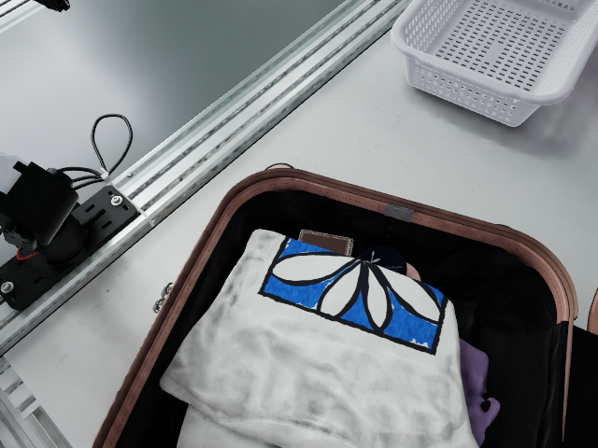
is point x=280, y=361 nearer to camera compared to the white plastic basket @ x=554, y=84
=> yep
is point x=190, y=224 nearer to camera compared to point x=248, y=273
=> nope
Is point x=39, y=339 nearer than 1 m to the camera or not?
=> yep
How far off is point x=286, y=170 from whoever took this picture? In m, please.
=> ~0.582 m
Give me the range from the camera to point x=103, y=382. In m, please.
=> ~0.594 m
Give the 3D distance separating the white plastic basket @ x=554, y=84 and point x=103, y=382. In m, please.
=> ~0.732 m
